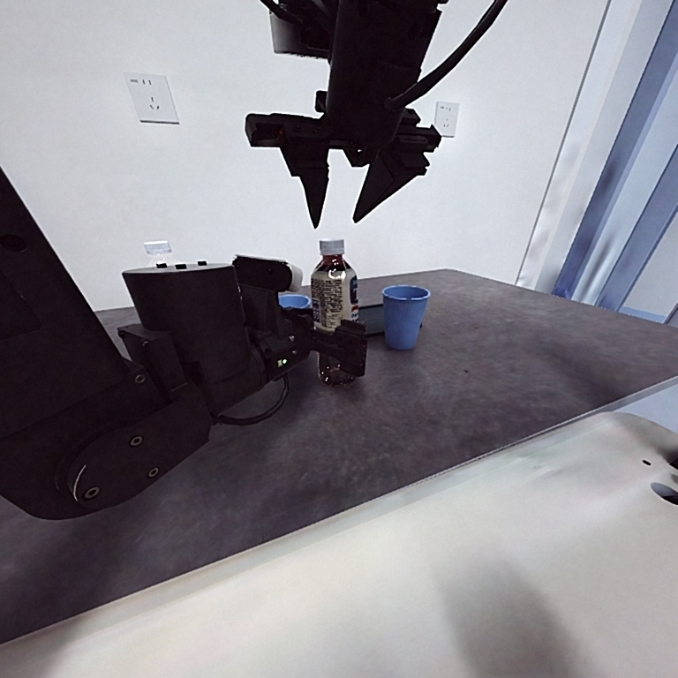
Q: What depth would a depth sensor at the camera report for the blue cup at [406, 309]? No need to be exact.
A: It's 38 centimetres away.
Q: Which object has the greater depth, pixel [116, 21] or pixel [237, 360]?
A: It would be pixel [116, 21].
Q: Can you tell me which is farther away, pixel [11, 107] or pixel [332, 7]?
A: Pixel [11, 107] lies farther out.
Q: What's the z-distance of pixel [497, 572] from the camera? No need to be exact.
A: Looks like 16 centimetres.
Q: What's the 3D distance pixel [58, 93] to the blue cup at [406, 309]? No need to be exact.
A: approx 92 centimetres
